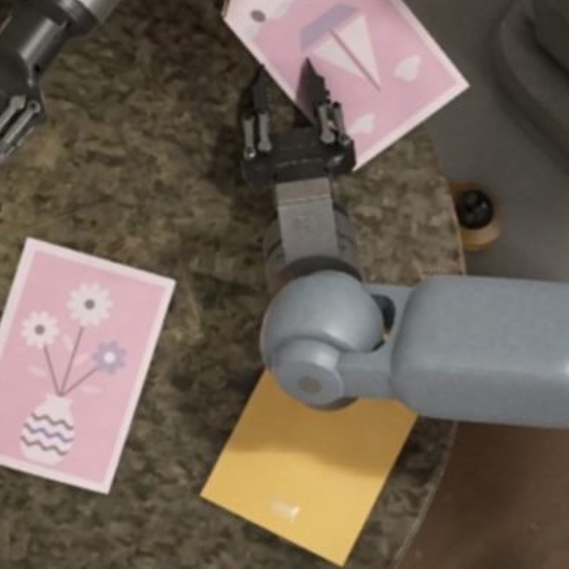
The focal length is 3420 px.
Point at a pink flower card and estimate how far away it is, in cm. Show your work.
Pixel: (100, 338)
Edges: (32, 473), (100, 258)
Size in the image = √((100 − 32)² + (473 − 258)²) = 225 px
True size ≈ 18.7 cm
Distance = focal length × true size ÷ size in the image = 3420 × 18.7 ÷ 225 = 284.2 cm
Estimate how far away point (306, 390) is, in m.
2.62
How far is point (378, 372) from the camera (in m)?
2.59
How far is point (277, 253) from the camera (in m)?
2.68
